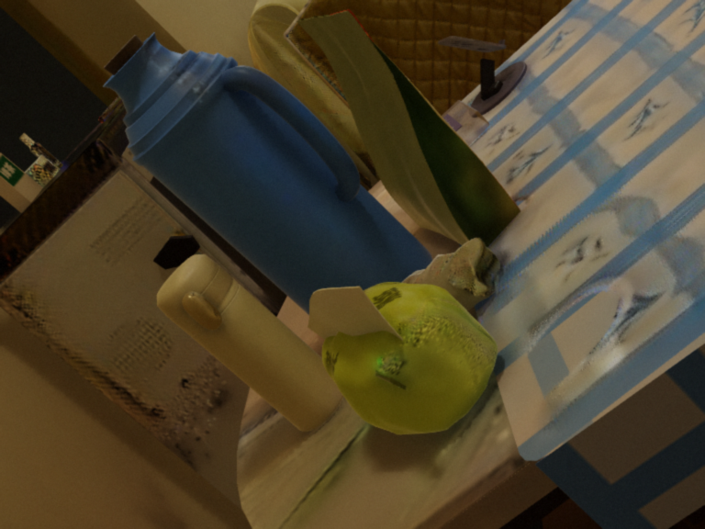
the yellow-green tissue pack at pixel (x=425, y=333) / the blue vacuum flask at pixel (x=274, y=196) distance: 25.6 centimetres.
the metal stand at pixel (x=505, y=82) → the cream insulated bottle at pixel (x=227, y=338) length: 53.2 centimetres.
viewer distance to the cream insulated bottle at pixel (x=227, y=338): 90.0 centimetres.
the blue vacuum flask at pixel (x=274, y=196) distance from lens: 92.3 centimetres.
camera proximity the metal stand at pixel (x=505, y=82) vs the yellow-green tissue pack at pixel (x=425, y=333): The yellow-green tissue pack.
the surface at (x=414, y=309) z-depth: 74.2 centimetres.
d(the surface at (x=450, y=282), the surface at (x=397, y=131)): 17.3 centimetres.
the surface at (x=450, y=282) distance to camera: 85.1 centimetres.
